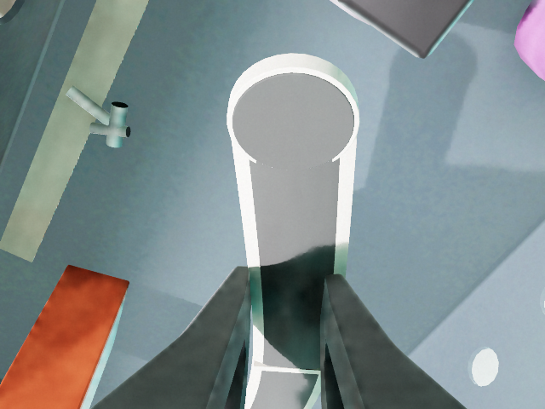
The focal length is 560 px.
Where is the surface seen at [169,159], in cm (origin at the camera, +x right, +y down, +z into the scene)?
(-2.9, -1.3, 15.9)

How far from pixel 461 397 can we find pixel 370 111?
0.290ft

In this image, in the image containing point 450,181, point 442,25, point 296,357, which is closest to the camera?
point 442,25

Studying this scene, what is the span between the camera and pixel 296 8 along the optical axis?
0.137 m

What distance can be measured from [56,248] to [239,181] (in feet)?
0.346

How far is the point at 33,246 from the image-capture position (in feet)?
0.574

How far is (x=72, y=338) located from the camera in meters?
0.156

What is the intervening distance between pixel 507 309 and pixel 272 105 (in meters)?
0.116

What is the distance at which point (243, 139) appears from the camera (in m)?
0.085

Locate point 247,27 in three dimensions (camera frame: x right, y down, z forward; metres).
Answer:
(-0.006, -0.044, 0.139)

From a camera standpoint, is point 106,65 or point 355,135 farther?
point 106,65

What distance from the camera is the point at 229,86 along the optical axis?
0.483ft

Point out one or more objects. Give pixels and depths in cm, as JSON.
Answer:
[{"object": "crossing grey cylinders", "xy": [111, 128], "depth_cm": 14.9}]

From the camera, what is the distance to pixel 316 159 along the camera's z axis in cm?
8.7

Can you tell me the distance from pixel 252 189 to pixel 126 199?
0.083 m

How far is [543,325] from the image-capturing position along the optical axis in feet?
0.494

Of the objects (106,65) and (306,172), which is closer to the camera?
(306,172)

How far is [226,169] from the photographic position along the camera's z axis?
16.0 centimetres
